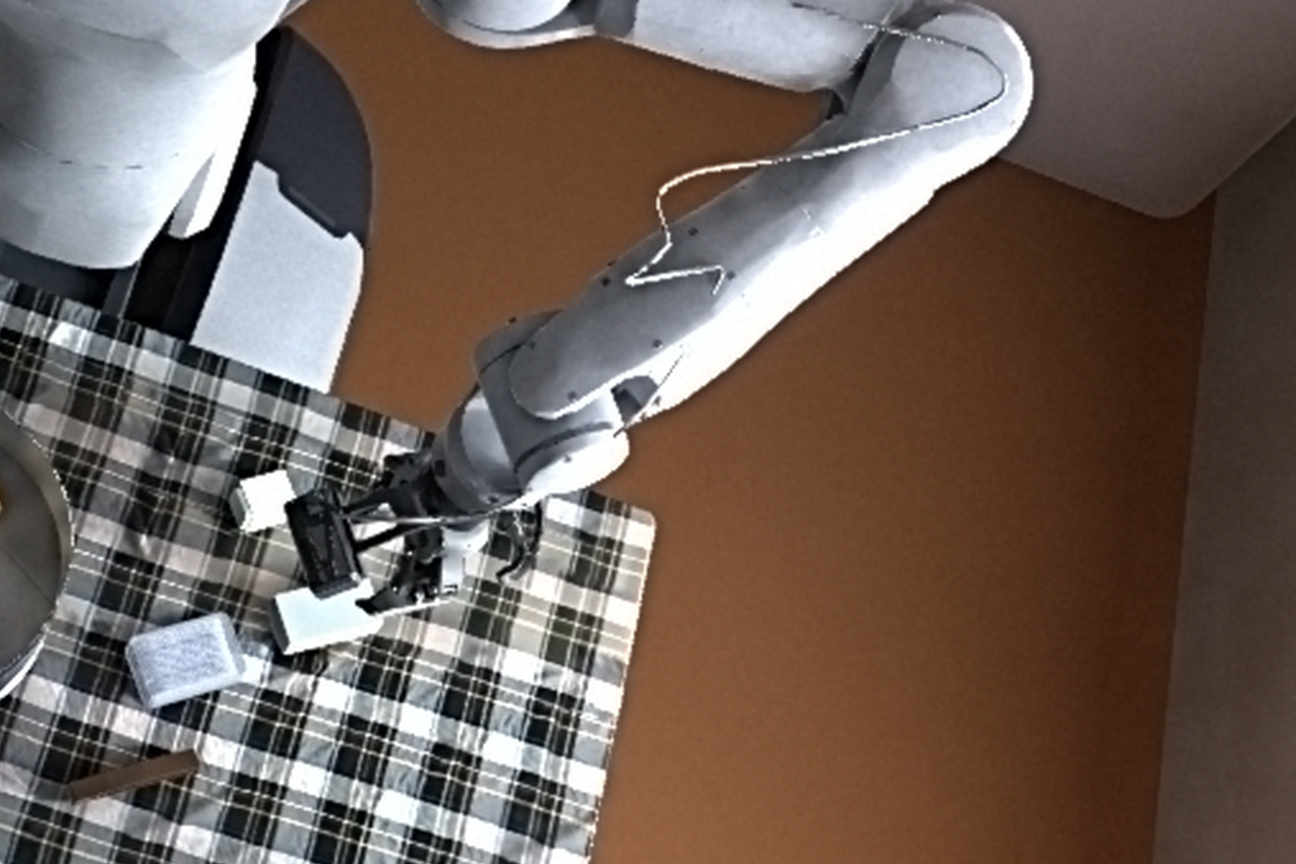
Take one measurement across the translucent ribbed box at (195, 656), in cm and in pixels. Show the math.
Physical span: about 8.2 cm
Endpoints: (133, 675), (237, 644)
Span in pixels = sqrt((237 - 133)^2 + (675 - 644)^2) = 109 px
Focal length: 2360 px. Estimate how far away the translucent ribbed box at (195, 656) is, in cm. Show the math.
Depth = focal length * physical span / span in pixels = 2360 * 8.2 / 109 = 177.5 cm
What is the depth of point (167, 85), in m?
1.625
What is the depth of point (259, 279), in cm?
237.7
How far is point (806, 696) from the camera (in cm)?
272.7
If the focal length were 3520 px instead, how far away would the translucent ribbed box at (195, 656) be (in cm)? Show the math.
Depth = focal length * physical span / span in pixels = 3520 * 8.2 / 109 = 264.8 cm
